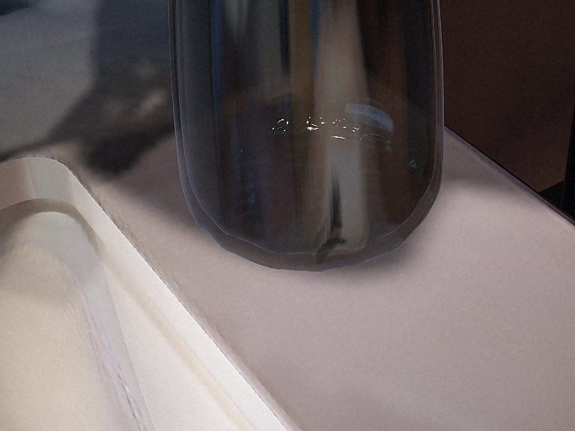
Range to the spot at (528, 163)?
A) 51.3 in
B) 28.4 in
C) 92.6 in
A
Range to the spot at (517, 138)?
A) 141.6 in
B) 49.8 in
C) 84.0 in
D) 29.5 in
B
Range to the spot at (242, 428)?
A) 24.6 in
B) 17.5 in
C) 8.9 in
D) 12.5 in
D
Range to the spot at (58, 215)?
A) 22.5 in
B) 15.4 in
B
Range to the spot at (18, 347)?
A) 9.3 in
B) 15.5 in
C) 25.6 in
B
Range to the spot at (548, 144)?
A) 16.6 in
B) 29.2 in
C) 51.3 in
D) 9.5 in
C
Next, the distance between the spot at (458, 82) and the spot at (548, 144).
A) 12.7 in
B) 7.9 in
B
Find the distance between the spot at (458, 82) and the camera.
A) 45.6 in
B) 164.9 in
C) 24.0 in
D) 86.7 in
A
